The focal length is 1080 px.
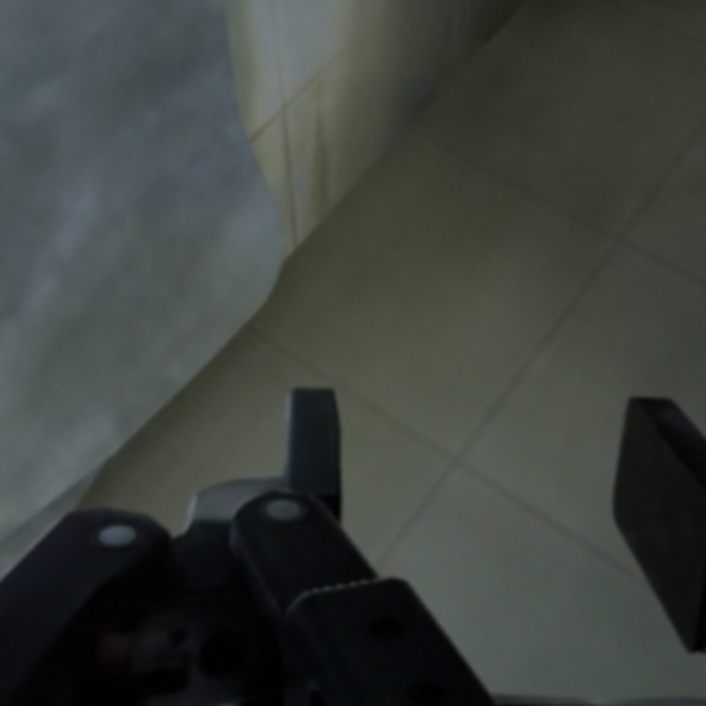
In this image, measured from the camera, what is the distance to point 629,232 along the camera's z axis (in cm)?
40.0

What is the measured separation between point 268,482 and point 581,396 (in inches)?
9.47

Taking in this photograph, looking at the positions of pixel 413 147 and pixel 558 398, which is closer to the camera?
pixel 558 398

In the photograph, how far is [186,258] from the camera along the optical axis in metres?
0.290

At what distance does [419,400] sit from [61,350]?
138mm

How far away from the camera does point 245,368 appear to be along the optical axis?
1.212ft

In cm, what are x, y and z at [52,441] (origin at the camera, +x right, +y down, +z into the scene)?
(-7.7, 2.3, 27.5)

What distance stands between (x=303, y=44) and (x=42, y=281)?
0.395 ft

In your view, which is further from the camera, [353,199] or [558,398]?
[353,199]

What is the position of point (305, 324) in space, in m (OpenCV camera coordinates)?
(-0.017, -0.010, 0.378)

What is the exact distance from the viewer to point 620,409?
36.2cm

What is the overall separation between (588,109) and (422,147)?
0.229 ft

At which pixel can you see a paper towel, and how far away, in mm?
[22, 303], 250 mm

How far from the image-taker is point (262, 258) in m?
0.314

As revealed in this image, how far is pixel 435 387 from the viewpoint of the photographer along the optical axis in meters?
0.366

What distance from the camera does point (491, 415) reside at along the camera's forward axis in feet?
1.183

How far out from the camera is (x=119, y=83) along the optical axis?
242mm
